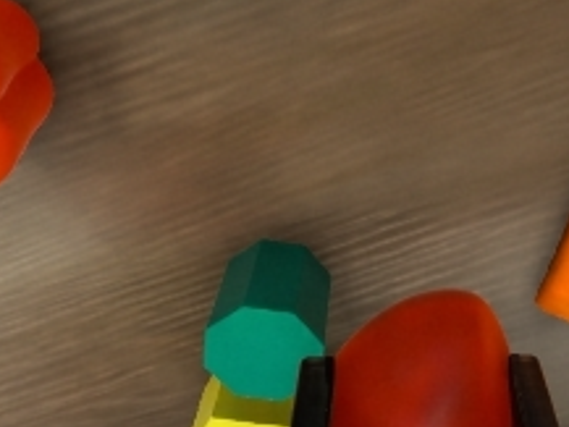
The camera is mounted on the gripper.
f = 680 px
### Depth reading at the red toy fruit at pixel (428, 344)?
Approx. 5.0 inches.

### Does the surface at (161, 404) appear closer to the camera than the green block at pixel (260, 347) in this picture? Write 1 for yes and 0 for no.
0

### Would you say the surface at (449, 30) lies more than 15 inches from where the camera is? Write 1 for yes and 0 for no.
0

